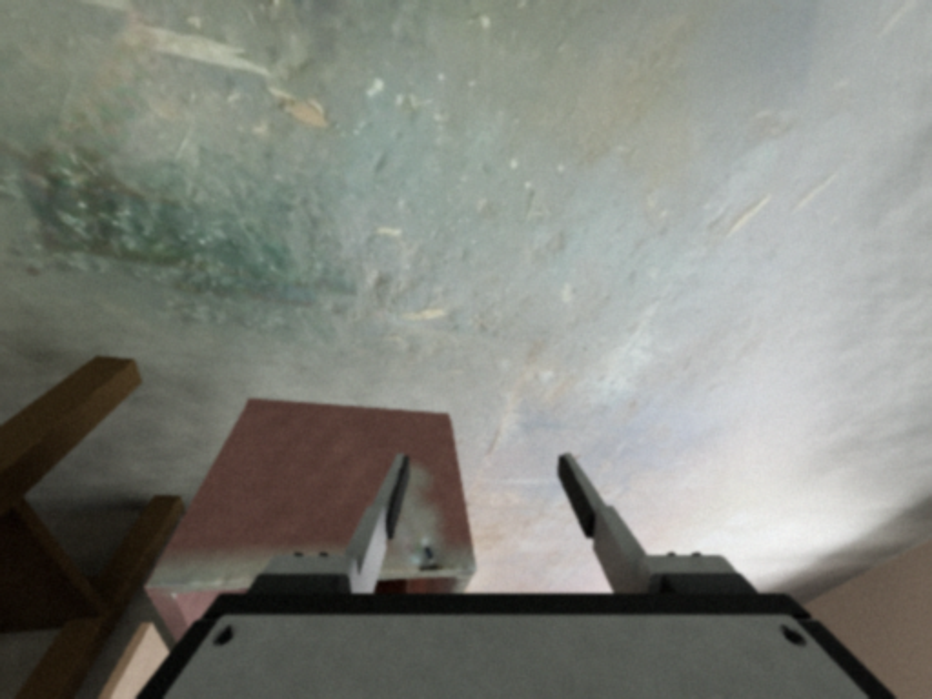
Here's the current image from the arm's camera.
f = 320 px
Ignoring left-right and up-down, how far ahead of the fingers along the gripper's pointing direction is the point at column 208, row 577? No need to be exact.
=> 9 centimeters
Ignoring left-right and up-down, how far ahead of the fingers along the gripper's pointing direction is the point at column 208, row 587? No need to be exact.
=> 9 centimeters
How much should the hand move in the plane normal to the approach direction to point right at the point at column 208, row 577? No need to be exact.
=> 26 centimeters to the left and 18 centimeters down
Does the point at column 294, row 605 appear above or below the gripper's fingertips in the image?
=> below
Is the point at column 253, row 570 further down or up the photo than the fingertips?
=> down
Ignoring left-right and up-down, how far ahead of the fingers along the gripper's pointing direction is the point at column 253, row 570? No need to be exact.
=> 10 centimeters
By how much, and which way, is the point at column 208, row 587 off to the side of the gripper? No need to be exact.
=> 26 centimeters to the left
